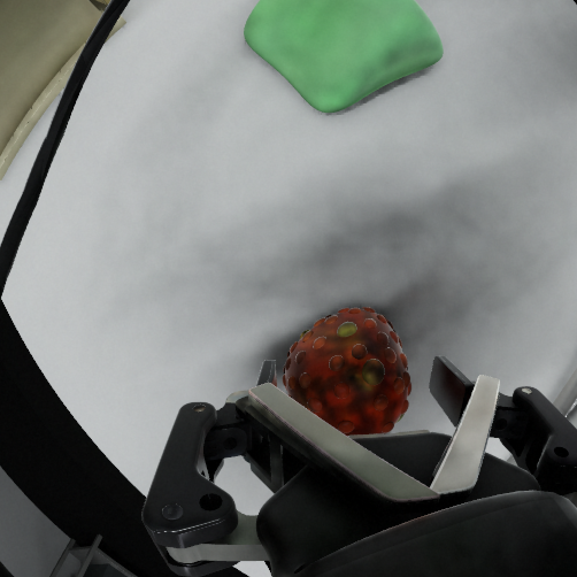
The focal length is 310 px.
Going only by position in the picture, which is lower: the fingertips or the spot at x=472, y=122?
The fingertips are lower in the picture.
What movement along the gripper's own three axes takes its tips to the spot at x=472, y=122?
The displacement from the fingertips to the spot at x=472, y=122 in the end-effector frame is 77 mm to the right, 148 mm up and 18 mm forward.
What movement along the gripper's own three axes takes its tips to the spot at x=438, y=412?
The displacement from the fingertips to the spot at x=438, y=412 in the end-effector frame is 68 mm to the right, 48 mm down and 17 mm forward.
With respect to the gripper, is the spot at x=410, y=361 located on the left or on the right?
Relative to the gripper, the spot at x=410, y=361 is on the right.
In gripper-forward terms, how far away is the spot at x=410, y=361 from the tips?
Projected onto the approach axis, the distance from the fingertips to the spot at x=410, y=361 comes to 16 mm.
